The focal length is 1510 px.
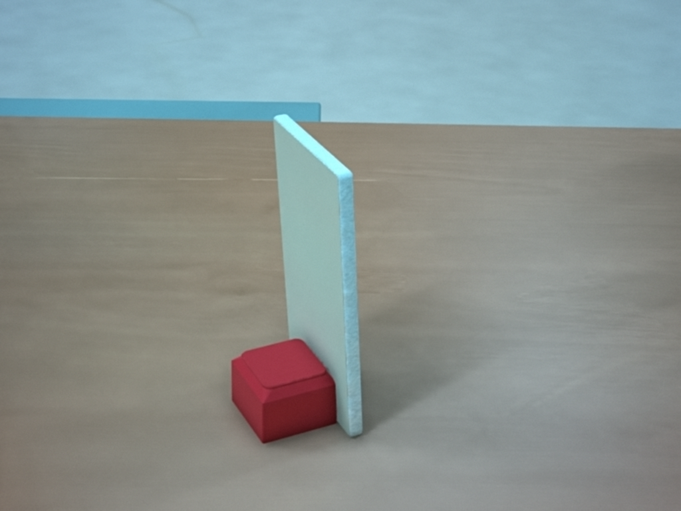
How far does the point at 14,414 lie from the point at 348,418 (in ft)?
0.430

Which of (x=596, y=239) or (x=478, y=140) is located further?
(x=478, y=140)

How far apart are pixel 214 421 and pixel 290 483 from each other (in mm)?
48

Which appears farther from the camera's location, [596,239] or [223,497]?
[596,239]

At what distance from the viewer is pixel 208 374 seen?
0.617 metres

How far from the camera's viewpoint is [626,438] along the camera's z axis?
58.6 cm

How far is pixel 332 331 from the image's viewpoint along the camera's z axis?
1.862 ft

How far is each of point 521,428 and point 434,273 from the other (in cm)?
11.8

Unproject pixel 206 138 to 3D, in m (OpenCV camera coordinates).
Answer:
(-0.071, -0.062, 0.803)

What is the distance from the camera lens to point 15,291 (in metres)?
0.669

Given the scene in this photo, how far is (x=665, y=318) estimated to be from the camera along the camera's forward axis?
659 millimetres

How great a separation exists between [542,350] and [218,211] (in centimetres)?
18.5

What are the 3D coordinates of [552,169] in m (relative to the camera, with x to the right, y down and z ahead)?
(0.110, -0.044, 0.779)

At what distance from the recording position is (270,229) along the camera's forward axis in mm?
720

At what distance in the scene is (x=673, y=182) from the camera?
769 mm

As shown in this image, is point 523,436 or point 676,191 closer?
point 523,436

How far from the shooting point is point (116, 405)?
0.598 metres
